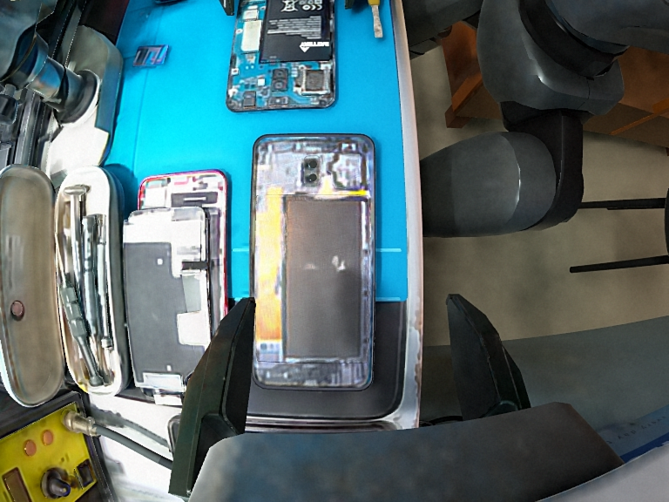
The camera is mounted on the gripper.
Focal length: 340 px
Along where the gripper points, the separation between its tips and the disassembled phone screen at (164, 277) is 4.8 centimetres.
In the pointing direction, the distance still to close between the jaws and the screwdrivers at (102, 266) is 4.8 centimetres.
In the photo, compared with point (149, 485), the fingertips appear higher.
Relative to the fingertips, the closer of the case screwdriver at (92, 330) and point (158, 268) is point (158, 268).
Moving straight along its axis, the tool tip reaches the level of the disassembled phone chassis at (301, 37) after 16.8 centimetres.
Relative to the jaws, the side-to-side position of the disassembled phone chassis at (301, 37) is 3.1 centimetres left.
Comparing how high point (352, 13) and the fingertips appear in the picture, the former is higher.
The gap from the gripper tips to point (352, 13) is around 21.3 centimetres.
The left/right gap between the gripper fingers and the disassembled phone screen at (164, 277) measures 11.6 centimetres left.
